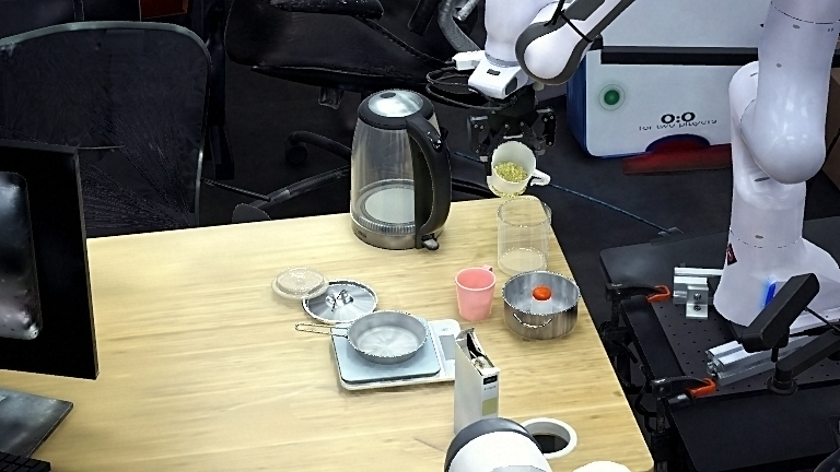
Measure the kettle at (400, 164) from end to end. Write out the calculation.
True size: about 26.2 cm
Edge pixels: (400, 89), (400, 250)
Size in the image = 250 - 89 = 161 px
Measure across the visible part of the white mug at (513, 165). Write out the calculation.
True size: about 8.2 cm
Edge pixels: (507, 142), (521, 190)
Size in the image = sqrt((521 - 507)^2 + (190 - 142)^2) = 50 px
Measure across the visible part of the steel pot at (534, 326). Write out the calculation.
True size: about 11.2 cm
Edge pixels: (504, 305), (577, 305)
Size in the image = 577 - 504 = 73 px
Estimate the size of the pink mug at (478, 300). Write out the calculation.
True size: about 8.3 cm
Edge pixels: (474, 267), (481, 320)
Size in the image = sqrt((481 - 474)^2 + (320 - 267)^2) = 53 px
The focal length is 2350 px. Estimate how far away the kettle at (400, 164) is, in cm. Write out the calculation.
Depth = focal length * true size / size in the image = 2350 * 26.2 / 161 = 382.4 cm
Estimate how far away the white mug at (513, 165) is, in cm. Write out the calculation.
Depth = focal length * true size / size in the image = 2350 * 8.2 / 50 = 385.4 cm
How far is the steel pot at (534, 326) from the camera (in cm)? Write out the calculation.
Depth = focal length * true size / size in the image = 2350 * 11.2 / 73 = 360.5 cm
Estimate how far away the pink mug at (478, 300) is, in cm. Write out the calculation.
Depth = focal length * true size / size in the image = 2350 * 8.3 / 53 = 368.0 cm
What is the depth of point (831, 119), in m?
5.379
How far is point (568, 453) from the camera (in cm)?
338.6
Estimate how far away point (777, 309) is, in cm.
306.7
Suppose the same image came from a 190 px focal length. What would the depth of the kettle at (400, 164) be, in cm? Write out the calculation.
Depth = focal length * true size / size in the image = 190 * 26.2 / 161 = 30.9 cm
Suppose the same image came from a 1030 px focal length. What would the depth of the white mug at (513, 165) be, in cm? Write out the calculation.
Depth = focal length * true size / size in the image = 1030 * 8.2 / 50 = 168.9 cm
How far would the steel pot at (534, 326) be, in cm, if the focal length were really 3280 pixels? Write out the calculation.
Depth = focal length * true size / size in the image = 3280 * 11.2 / 73 = 503.2 cm
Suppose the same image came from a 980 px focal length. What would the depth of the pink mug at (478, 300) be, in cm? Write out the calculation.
Depth = focal length * true size / size in the image = 980 * 8.3 / 53 = 153.5 cm
